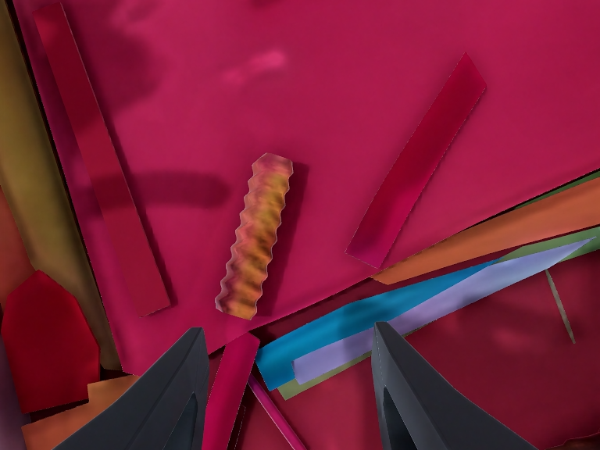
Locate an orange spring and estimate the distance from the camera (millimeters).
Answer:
[241,301], 162 millimeters

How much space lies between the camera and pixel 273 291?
0.579 feet

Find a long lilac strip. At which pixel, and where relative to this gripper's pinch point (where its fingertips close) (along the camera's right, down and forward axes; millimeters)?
(462, 293), offset (67, -2, 71)

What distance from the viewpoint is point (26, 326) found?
0.178m

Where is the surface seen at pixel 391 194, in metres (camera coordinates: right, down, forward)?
(0.036, -0.012, 0.181)

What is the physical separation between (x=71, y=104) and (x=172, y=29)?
5.3 centimetres

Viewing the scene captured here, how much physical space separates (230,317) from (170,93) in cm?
9.7

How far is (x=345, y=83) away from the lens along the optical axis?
0.632 ft

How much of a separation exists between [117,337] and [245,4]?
149mm

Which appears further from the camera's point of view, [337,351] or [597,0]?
[597,0]

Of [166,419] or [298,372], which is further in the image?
[298,372]

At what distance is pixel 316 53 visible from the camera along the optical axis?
19.5cm

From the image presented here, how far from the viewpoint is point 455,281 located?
18.2 centimetres

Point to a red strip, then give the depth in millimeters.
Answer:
(111, 183), 180 millimeters

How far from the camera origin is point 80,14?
0.199 meters

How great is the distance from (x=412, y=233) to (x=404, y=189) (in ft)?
0.058

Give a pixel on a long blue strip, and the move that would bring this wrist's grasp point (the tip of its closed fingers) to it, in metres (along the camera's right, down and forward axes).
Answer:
(274, 362), offset (-0.007, 0.024, 0.065)

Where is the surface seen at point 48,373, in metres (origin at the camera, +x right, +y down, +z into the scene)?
(-0.097, 0.057, 0.175)

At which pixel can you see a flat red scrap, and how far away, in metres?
[55, 375], 0.175 metres

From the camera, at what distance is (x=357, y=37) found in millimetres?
197

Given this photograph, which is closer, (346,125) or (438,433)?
(438,433)

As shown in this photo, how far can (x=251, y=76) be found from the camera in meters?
0.193
